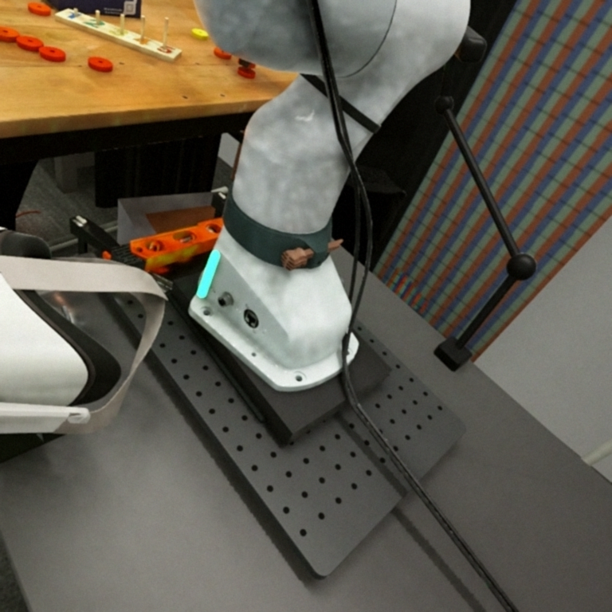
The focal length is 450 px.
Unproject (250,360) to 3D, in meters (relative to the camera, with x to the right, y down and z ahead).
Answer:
(-0.061, 0.060, 0.491)

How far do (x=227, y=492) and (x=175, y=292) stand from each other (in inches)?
9.66

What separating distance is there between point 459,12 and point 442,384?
0.464m

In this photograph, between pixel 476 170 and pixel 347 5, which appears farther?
pixel 476 170

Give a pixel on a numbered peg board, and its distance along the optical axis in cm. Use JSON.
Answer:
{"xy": [107, 29], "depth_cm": 81.9}

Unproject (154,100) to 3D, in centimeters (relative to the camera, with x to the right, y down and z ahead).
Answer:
(-24.1, -32.7, 71.0)

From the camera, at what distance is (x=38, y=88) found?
0.628m

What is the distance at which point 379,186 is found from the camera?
1361 mm

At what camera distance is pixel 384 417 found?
544mm

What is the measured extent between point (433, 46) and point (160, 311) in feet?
1.117

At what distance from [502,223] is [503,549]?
419mm

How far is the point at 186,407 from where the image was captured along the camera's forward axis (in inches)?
19.83

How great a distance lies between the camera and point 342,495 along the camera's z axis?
1.505ft

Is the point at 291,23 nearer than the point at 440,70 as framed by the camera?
Yes

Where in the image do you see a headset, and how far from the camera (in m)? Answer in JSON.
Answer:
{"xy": [52, 382], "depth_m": 0.318}

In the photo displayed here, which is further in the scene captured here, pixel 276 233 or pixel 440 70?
pixel 440 70

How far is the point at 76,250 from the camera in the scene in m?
1.601

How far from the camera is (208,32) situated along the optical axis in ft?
1.038

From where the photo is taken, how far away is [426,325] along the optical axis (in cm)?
73.9
